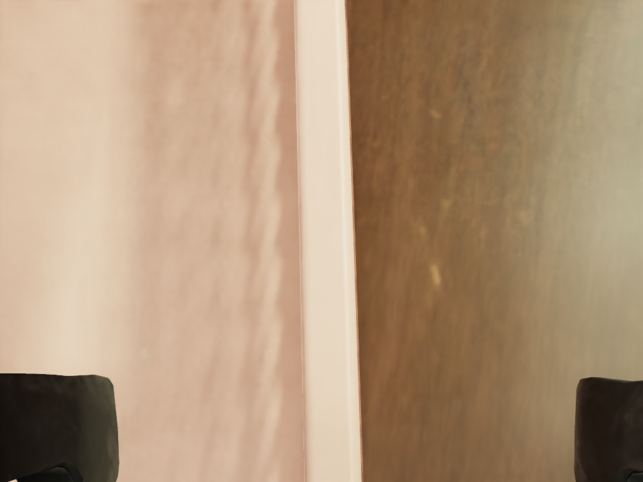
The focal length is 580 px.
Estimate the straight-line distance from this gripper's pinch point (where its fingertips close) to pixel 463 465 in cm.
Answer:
7.4

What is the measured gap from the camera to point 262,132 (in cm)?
15.6

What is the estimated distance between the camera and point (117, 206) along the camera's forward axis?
156mm

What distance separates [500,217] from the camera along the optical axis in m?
0.15

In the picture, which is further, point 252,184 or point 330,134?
point 252,184

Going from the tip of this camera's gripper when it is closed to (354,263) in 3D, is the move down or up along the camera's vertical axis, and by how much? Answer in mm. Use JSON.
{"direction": "up", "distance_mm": 25}

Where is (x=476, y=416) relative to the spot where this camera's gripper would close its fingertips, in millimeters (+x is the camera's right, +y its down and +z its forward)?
(35, 16, 62)

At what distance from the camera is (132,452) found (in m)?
0.15

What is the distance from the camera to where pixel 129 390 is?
0.15 meters

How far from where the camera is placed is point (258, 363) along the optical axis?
14.8cm

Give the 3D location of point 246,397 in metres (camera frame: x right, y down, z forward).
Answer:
(-0.019, 0.039, 0.147)

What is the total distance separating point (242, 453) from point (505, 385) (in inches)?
2.67

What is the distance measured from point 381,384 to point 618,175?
8.2cm

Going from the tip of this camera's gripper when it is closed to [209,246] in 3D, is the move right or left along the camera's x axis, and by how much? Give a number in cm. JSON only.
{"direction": "left", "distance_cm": 3.3}

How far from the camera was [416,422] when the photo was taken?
14.6 centimetres

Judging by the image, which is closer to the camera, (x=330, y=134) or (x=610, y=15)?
(x=330, y=134)

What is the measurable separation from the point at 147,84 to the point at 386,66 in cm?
6.6

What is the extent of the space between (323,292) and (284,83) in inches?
4.07

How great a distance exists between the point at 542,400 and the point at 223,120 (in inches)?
4.30

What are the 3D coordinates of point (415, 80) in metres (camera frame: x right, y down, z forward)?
(0.025, -0.044, 0.159)

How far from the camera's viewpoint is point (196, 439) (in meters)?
0.15

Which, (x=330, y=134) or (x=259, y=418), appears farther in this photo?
(x=259, y=418)

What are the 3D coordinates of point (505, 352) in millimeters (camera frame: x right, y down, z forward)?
(46, 28, 147)

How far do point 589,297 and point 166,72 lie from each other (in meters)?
0.13

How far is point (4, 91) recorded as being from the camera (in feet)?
0.54
